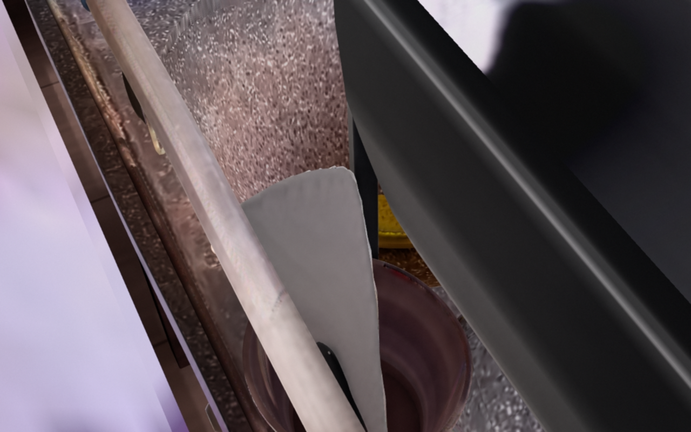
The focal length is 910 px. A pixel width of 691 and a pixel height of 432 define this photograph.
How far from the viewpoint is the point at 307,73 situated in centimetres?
107.5

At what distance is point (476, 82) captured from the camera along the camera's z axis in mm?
355

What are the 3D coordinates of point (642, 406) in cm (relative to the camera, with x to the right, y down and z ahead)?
(11.4, 7.3, 34.8)

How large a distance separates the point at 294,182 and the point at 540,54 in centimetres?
23.6

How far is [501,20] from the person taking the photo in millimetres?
362

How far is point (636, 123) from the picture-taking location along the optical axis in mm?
323

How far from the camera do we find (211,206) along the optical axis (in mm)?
502

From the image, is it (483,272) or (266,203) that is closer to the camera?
(483,272)

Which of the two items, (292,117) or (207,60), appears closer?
(207,60)

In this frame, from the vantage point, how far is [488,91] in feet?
1.148

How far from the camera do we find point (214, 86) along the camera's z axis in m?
0.984

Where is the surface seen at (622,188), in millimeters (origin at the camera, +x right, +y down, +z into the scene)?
(96, -10, 312)

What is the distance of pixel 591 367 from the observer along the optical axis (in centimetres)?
37.2

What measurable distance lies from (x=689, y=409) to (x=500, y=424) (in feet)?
1.528

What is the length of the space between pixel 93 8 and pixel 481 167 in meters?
0.327

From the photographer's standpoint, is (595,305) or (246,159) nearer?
(595,305)

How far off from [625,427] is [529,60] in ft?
0.496
